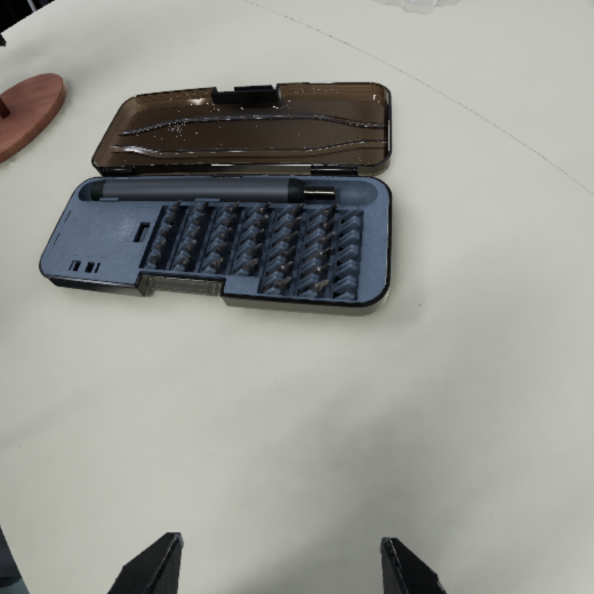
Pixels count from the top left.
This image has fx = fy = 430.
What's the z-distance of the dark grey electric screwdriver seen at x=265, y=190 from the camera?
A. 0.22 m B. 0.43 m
A. 0.22 m
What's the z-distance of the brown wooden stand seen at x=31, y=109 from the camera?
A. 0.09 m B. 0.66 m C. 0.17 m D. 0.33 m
D. 0.33 m
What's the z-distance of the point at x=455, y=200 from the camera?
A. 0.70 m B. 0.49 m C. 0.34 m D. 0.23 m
D. 0.23 m
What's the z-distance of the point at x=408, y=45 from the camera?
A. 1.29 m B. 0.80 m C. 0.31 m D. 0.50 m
C. 0.31 m
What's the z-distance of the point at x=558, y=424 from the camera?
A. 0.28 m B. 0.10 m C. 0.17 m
C. 0.17 m
